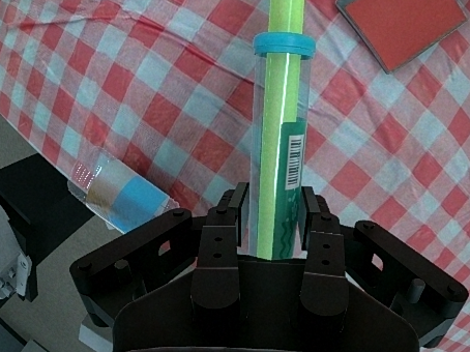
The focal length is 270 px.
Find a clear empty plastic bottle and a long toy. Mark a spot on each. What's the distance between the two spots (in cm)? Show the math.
Clear empty plastic bottle: at (95, 168), depth ≈ 20.9 cm
Long toy: at (276, 71), depth ≈ 11.7 cm
Offset across the image ≈ 17.1 cm
Depth offset = 20.9 − 11.7 = 9.2 cm
Distance = √(offset across the image² + depth offset²) = √(17.1² + 9.2²) = 19.4 cm
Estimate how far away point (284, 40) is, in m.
0.11
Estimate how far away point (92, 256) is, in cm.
7.3
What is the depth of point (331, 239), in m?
0.09
